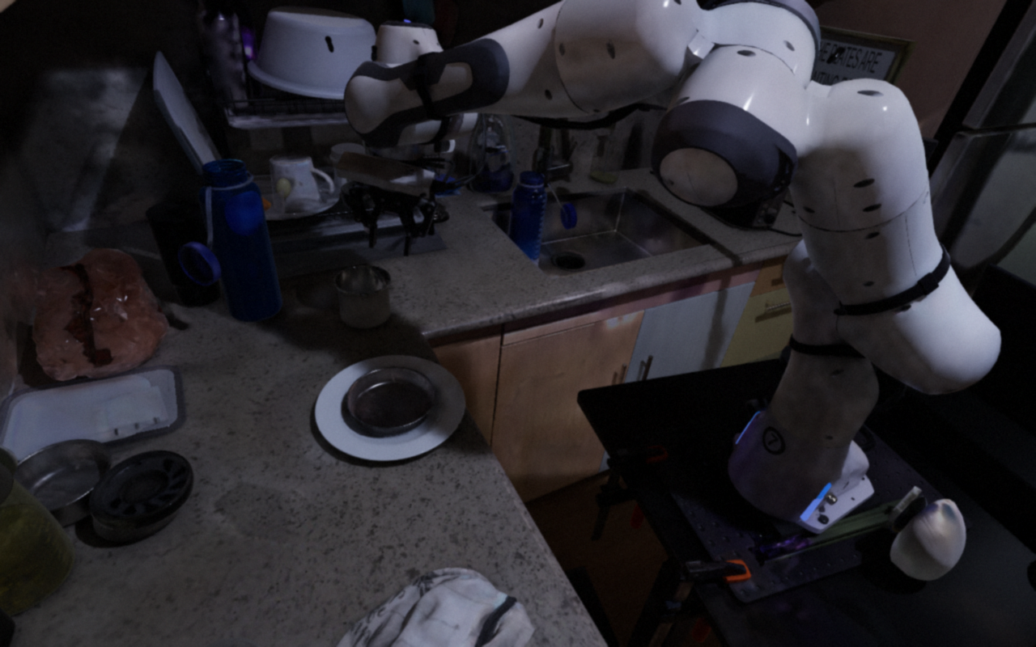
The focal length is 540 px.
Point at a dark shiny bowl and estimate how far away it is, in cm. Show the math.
Location: (376, 411)
Endpoints: (348, 411), (435, 390)
Size in the image = √((435 - 348)² + (411 - 390)²) = 89 px
True size ≈ 13.2 cm
Distance = focal length × true size / size in the image = 540 × 13.2 / 89 = 80.1 cm
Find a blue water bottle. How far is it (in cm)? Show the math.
Location: (227, 225)
Endpoints: (222, 159), (253, 321)
Size in the image = √((253 - 222)² + (321 - 159)²) = 165 px
True size ≈ 27.8 cm
Distance = focal length × true size / size in the image = 540 × 27.8 / 165 = 91.0 cm
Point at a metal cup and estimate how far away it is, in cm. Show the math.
Location: (363, 285)
Endpoints: (362, 265), (362, 328)
Size in the image = 328 - 265 = 63 px
True size ≈ 12.3 cm
Distance = focal length × true size / size in the image = 540 × 12.3 / 63 = 105.4 cm
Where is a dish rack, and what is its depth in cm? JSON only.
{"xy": [284, 108], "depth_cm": 111.8}
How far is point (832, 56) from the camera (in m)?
0.513
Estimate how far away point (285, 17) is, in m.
0.973
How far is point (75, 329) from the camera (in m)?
0.773
